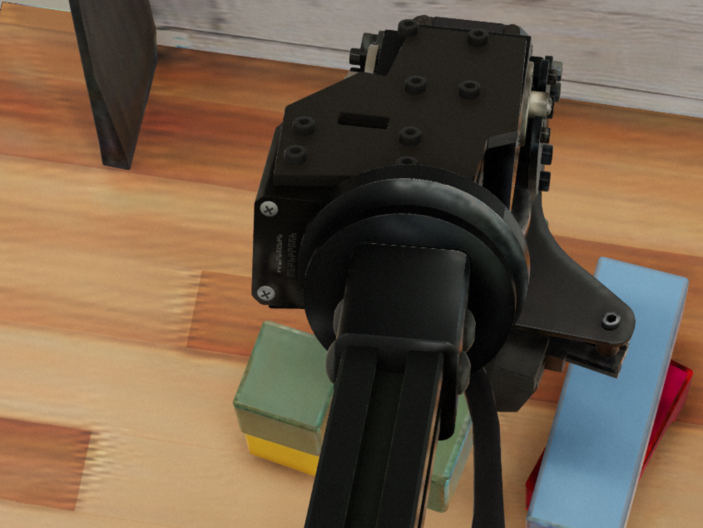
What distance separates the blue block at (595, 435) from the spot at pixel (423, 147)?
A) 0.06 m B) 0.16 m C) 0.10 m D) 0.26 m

D

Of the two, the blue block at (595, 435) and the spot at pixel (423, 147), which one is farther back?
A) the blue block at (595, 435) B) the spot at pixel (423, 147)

A

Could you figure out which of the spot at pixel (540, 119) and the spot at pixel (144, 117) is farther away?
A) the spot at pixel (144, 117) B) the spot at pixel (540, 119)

A

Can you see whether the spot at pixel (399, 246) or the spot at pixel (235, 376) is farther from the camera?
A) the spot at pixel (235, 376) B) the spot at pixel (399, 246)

A

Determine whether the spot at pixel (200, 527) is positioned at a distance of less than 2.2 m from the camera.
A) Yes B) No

A

